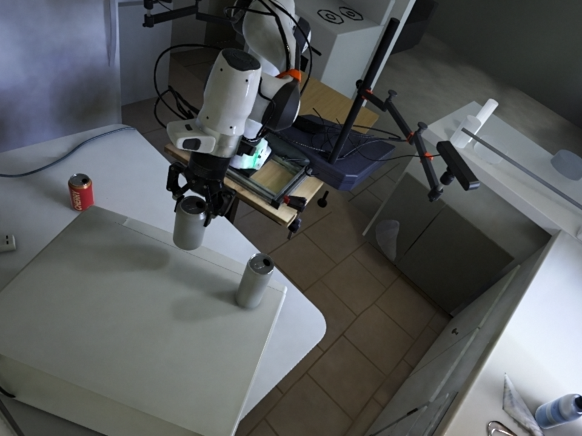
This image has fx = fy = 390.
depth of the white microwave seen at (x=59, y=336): 76 cm
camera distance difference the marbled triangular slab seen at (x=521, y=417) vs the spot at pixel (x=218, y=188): 22 cm
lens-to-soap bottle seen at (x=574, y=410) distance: 94 cm
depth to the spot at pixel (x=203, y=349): 81 cm
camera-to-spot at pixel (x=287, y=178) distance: 171 cm
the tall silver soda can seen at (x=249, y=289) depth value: 84 cm
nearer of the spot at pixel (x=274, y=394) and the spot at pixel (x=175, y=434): The spot at pixel (x=175, y=434)
